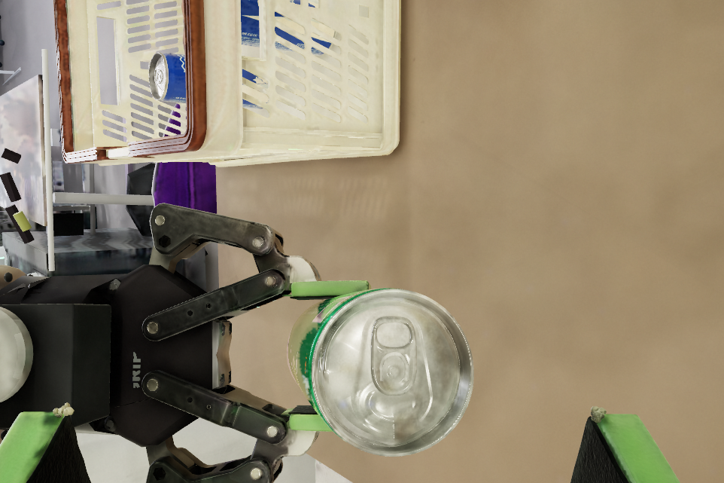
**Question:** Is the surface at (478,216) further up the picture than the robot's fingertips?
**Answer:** Yes

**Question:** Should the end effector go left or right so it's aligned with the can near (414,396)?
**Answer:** Right

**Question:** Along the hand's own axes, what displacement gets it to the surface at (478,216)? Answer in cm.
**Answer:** 11.6 cm to the right / 12.2 cm down / 37.7 cm forward

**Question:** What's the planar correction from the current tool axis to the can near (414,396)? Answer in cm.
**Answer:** 2.5 cm to the right / 4.5 cm down

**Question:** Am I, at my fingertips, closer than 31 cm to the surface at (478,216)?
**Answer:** No

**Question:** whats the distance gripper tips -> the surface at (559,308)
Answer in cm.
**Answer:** 37.4 cm

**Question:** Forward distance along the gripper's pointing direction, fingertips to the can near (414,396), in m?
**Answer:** 0.058 m

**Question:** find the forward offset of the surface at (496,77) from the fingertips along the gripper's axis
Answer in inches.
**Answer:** 15.9 in

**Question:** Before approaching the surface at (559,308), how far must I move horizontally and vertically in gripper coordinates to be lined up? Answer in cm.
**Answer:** 16.4 cm to the right / 16.0 cm down

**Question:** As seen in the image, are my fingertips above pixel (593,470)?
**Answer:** Yes

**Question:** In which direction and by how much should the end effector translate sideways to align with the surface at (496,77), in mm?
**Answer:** 125 mm to the right

